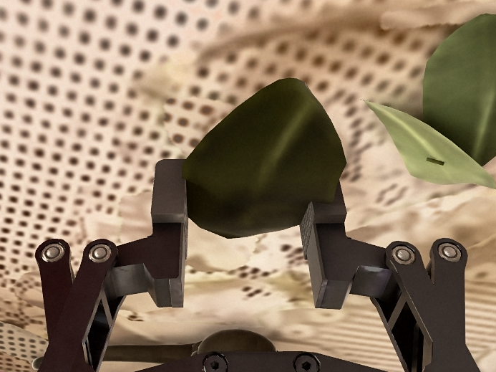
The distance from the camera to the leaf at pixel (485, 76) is 6.8 in.
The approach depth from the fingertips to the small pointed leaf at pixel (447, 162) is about 1.6 in.
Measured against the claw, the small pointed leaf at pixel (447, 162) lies right.
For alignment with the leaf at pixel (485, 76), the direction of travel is right.
